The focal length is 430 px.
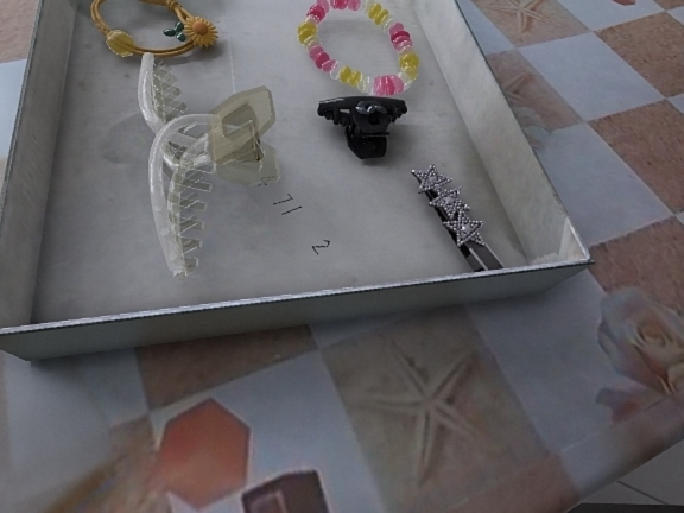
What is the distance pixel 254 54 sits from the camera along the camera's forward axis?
0.771 feet

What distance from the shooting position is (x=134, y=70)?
212 millimetres

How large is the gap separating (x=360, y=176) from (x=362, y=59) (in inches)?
3.37

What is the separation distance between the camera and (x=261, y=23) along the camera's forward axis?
249mm

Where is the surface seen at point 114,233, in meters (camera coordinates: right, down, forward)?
(-0.093, -0.009, 0.168)

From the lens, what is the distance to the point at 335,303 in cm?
15.4

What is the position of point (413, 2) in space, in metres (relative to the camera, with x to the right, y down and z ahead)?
(0.046, -0.164, 0.284)

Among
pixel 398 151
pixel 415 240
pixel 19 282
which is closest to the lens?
pixel 19 282

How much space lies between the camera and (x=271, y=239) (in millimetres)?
182

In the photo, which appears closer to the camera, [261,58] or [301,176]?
[301,176]

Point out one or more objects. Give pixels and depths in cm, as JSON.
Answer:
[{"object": "pink yellow beaded bracelet", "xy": [384, 20], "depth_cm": 25.8}, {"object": "silver star hair clip", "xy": [470, 248], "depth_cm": 19.0}, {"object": "yellow flower hair tie", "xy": [198, 30], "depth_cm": 22.1}]

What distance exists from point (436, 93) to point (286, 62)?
3.38 inches

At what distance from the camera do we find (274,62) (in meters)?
0.235

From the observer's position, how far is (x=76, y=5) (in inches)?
9.00

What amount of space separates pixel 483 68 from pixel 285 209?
124 millimetres

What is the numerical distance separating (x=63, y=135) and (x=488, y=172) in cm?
20.4

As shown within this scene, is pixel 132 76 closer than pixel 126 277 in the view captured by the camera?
No

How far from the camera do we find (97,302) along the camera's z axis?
15.4 cm
